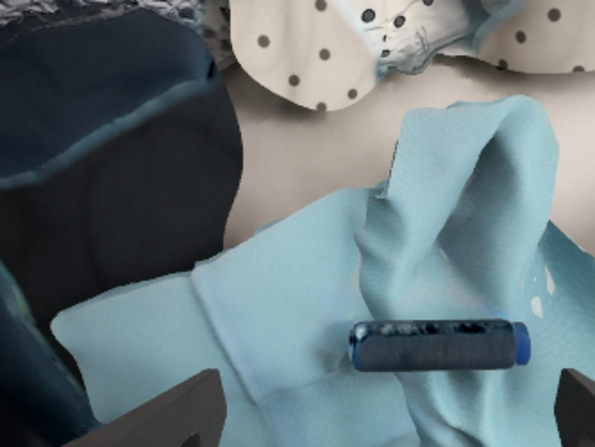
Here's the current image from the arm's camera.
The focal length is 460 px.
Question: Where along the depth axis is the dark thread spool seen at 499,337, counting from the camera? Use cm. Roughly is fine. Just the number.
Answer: 14

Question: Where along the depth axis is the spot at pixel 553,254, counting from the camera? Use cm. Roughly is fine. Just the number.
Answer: 17

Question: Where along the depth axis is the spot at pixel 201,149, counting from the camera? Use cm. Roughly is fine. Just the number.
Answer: 20

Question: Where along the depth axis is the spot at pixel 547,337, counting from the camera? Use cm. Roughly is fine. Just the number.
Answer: 15

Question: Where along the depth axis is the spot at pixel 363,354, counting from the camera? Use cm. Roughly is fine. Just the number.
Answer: 15

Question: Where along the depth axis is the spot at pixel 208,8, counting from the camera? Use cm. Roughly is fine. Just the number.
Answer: 22

